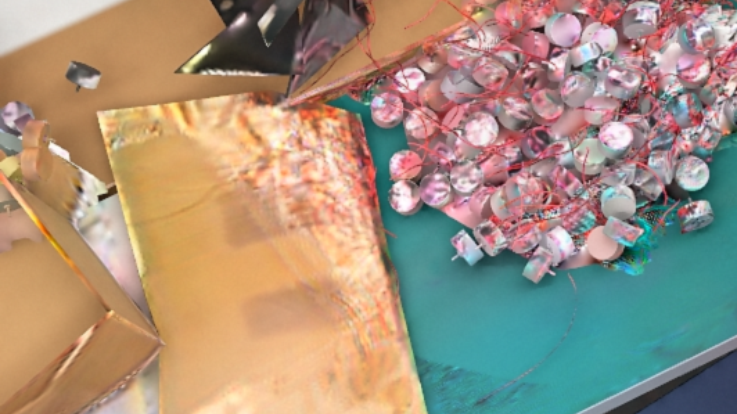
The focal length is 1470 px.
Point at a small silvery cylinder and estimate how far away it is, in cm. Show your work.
Pixel: (691, 31)
Edge pixels: (678, 45), (713, 28)
Span in pixels = sqrt((713 - 678)^2 + (45 - 28)^2) = 39 px
True span ≈ 2.7 cm
Distance = focal length * true span / span in pixels = 1470 * 2.7 / 39 = 101.8 cm
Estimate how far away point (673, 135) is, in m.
1.067
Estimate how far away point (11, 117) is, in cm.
109.9
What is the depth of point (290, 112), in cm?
109.9
